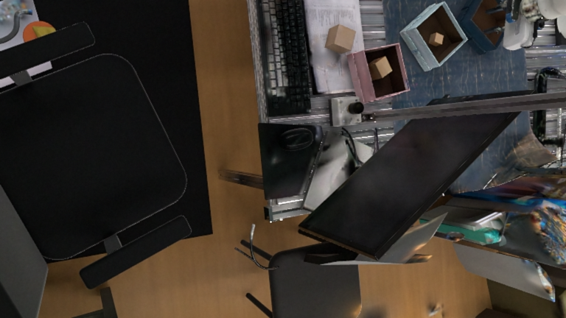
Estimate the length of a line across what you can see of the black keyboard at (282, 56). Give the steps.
True size ≈ 13.1 cm
Edge pixels: (261, 59), (306, 54)
Size in the image = √((306 − 261)² + (59 − 54)²) = 45 px
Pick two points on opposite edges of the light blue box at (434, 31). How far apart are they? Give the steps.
True size ≈ 15.6 cm
Edge pixels: (423, 14), (450, 55)
Size in the image = √((450 − 423)² + (55 − 14)²) = 49 px
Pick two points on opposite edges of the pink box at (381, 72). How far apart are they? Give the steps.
True size ≈ 15.6 cm
Edge pixels: (375, 47), (387, 96)
Size in the image = √((387 − 375)² + (96 − 47)²) = 50 px
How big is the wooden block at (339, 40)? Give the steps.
True size ≈ 8.1 cm
Edge pixels: (337, 52), (343, 25)
Size in the image = √((343 − 337)² + (52 − 25)²) = 28 px
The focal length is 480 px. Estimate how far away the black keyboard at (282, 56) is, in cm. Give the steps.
Depth = focal length × true size / size in the image = 480 × 13.1 / 45 = 139.7 cm
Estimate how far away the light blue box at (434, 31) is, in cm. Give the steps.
Depth = focal length × true size / size in the image = 480 × 15.6 / 49 = 152.8 cm
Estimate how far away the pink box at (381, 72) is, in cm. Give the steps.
Depth = focal length × true size / size in the image = 480 × 15.6 / 50 = 149.8 cm
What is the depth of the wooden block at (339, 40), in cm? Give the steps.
Depth = focal length × true size / size in the image = 480 × 8.1 / 28 = 138.9 cm
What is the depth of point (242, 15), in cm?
207.8
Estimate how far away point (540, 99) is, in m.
0.926
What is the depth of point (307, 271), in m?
1.744
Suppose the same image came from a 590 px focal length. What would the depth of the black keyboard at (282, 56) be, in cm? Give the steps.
Depth = focal length × true size / size in the image = 590 × 13.1 / 45 = 171.8 cm
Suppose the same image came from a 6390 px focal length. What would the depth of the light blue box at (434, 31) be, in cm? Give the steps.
Depth = focal length × true size / size in the image = 6390 × 15.6 / 49 = 2034.4 cm
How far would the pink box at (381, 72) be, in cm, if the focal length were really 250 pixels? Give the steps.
Depth = focal length × true size / size in the image = 250 × 15.6 / 50 = 78.0 cm
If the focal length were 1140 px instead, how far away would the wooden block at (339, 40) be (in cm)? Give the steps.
Depth = focal length × true size / size in the image = 1140 × 8.1 / 28 = 329.8 cm
